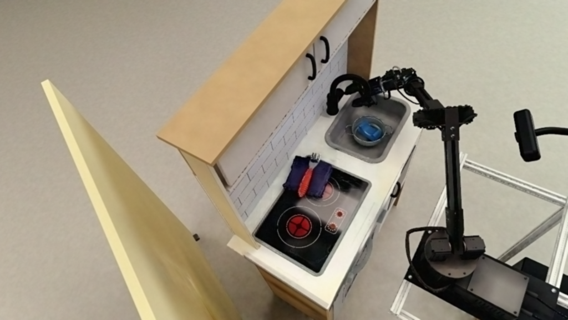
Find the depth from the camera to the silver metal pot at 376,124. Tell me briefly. About 107.2 cm from the camera.
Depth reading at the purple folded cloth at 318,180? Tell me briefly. Approximately 90.0 cm.
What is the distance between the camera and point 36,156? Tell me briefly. Close to 200.8 cm.
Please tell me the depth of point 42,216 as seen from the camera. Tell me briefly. Its depth is about 177.9 cm.
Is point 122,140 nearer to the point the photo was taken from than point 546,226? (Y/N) N.
